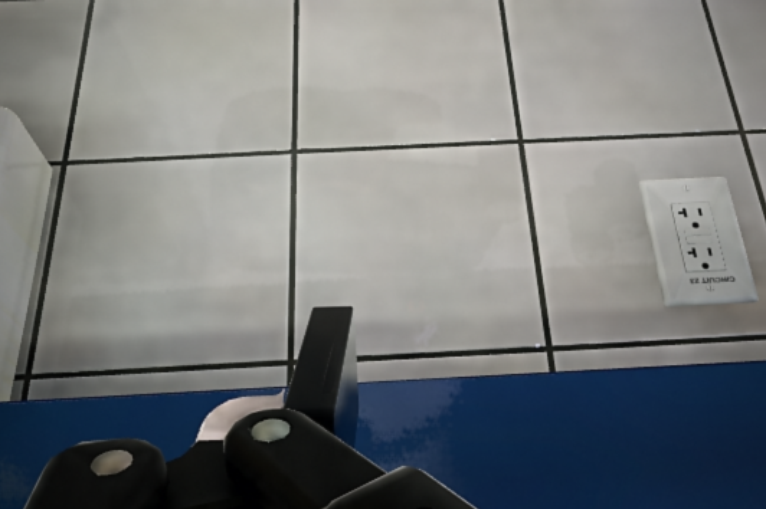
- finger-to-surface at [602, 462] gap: 12.2 centimeters
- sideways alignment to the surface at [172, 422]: 11.0 centimeters to the left
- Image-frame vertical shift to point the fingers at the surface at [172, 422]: Down
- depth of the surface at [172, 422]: 28.2 centimeters
